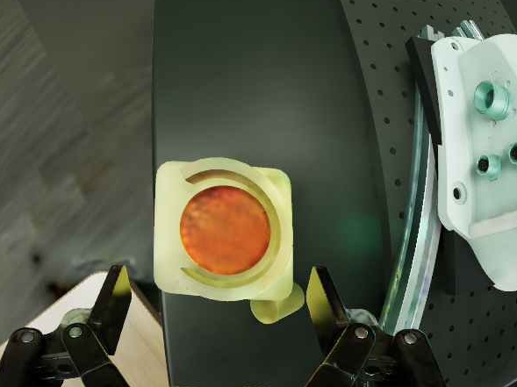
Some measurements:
Does the stop button have a width larger than 0.1 m? (yes/no)

No

Guess how far the stop button is from the lens. [meters] Leave out the unit.

0.132

